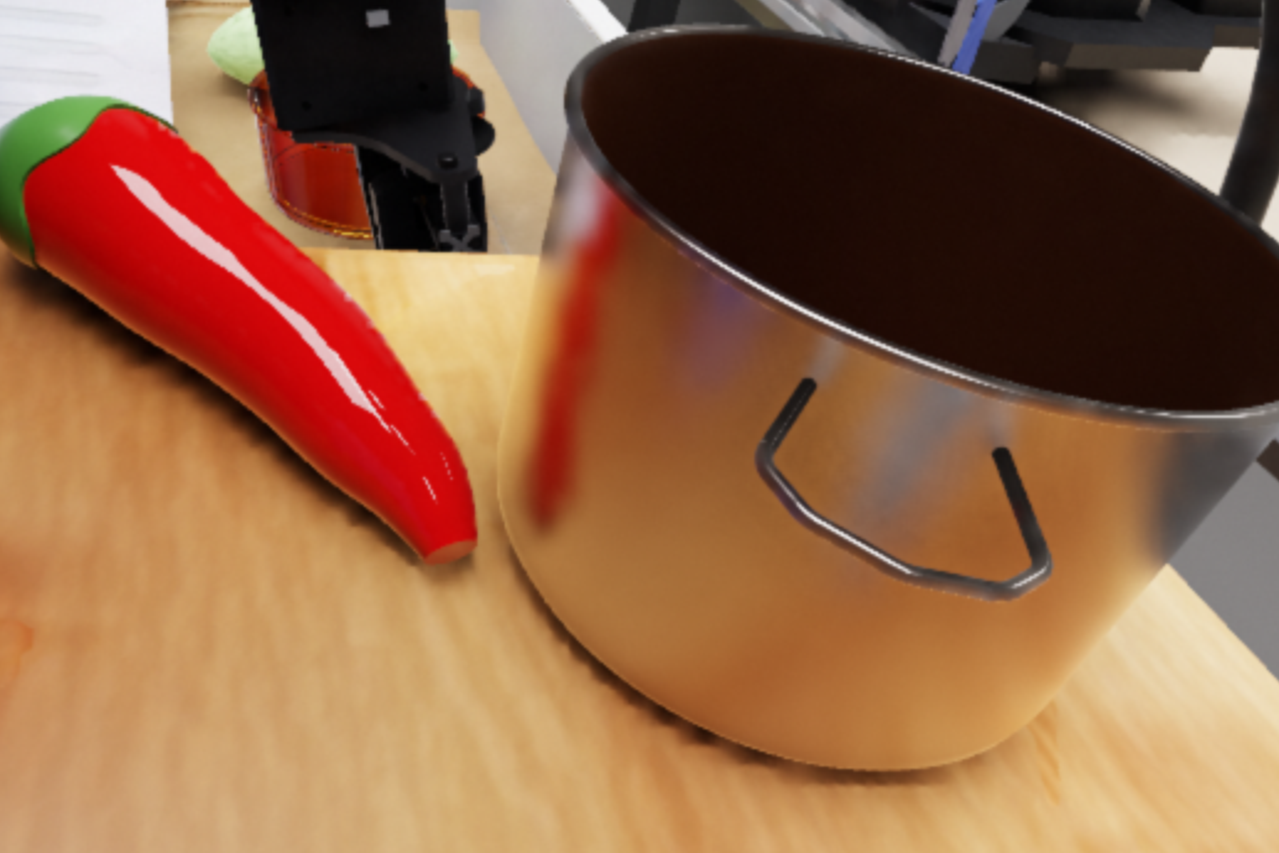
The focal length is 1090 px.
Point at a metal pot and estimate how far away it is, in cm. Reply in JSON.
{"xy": [936, 312], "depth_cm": 19.7}
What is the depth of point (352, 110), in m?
0.277
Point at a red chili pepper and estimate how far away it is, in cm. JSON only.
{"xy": [124, 186], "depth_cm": 17.0}
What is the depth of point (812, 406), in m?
0.110
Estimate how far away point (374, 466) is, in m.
0.154
